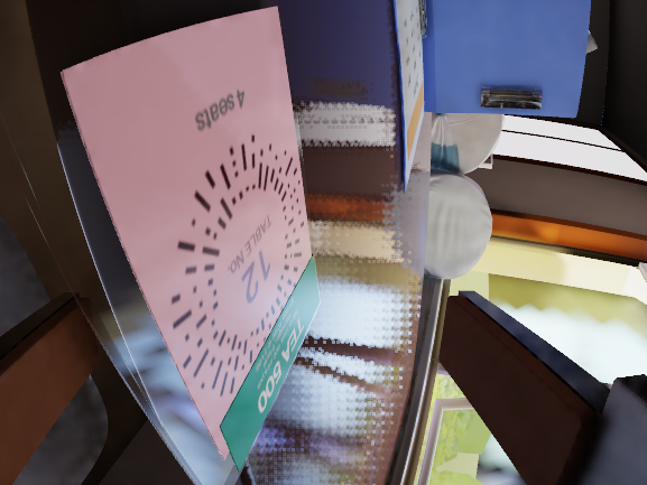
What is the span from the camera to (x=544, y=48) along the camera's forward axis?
0.525 m

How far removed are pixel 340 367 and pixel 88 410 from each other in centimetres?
34.8

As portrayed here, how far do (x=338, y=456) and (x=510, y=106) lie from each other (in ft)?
1.775

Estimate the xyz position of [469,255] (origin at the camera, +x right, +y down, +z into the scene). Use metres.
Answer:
(0.590, 0.042, 1.663)

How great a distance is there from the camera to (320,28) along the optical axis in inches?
6.58

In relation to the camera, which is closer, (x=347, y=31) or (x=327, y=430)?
(x=347, y=31)

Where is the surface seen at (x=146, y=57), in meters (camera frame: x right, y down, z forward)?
(-0.031, -0.035, 0.069)

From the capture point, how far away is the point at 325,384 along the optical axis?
0.228 m

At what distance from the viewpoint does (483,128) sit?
4.756ft

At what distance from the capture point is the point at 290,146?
0.139 meters

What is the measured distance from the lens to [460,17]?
0.517 meters

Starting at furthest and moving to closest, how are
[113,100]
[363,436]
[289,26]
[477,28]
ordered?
[477,28] > [363,436] > [289,26] > [113,100]

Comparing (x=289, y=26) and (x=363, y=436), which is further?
(x=363, y=436)

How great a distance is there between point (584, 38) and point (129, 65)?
2.186ft

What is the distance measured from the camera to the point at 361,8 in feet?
0.761

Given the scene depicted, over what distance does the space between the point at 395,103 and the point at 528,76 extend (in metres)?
0.332

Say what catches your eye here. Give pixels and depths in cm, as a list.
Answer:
- menu folder (489, 5): 49.9 cm

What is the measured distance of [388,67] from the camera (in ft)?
1.066
